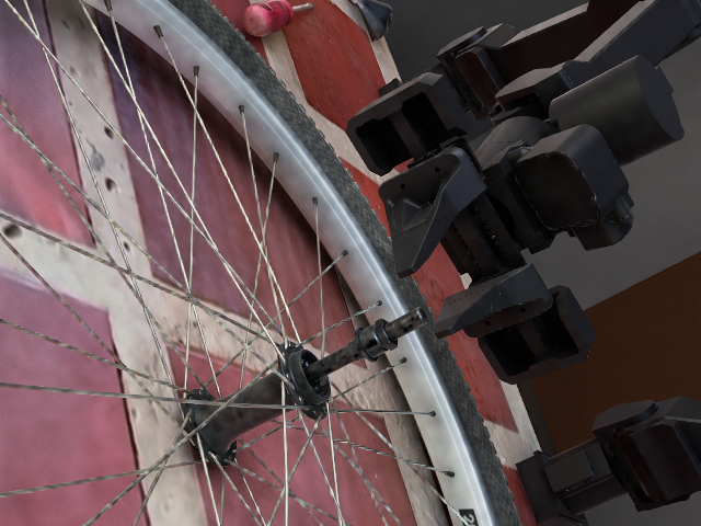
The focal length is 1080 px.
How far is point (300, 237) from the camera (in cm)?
83.3
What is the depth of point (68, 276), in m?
0.548
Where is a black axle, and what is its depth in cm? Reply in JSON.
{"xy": [383, 335], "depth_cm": 53.3}
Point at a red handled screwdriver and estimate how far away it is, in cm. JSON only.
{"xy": [264, 16], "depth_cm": 93.9}
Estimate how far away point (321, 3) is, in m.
1.210
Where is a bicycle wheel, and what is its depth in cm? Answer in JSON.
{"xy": [328, 206], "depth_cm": 80.8}
